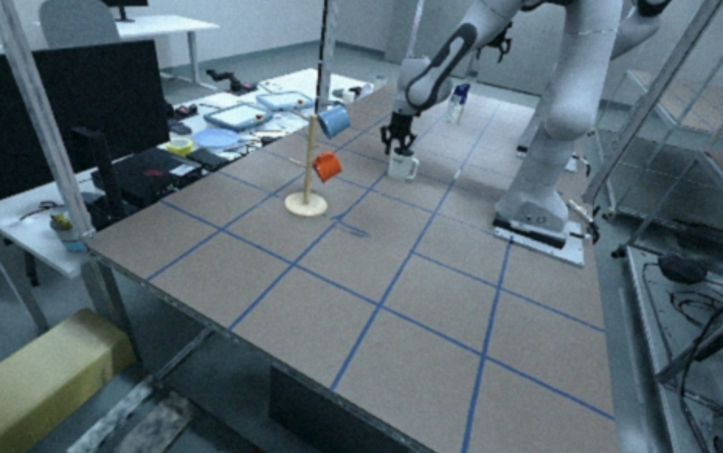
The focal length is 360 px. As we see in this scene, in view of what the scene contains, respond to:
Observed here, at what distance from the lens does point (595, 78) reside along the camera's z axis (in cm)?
92.3

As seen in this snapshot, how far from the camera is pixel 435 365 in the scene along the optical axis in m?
0.736

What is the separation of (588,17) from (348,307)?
862 mm

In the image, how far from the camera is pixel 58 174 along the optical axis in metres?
0.713

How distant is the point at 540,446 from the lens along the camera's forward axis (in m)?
0.646

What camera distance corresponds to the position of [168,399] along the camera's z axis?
91.8cm

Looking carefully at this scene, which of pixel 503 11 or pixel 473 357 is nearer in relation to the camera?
pixel 473 357

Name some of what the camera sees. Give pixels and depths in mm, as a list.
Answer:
- teach pendant [236, 115]: 1744 mm
- light wooden cup stand [309, 204]: 1110 mm
- blue plate [221, 141]: 1561 mm
- light blue cup [339, 117]: 952 mm

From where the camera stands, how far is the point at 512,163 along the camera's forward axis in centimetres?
166.3

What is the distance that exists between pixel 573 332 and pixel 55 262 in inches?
51.00

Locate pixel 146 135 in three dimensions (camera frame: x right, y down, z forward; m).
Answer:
(-0.697, -0.292, 1.089)

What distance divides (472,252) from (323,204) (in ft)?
1.528

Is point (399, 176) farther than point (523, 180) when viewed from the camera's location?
Yes

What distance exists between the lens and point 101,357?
91.3cm

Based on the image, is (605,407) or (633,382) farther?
(633,382)

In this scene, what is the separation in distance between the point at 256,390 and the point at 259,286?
2.381 ft

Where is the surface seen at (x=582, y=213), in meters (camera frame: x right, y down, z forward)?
(0.756, -0.044, 1.327)

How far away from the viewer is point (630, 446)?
1587 millimetres
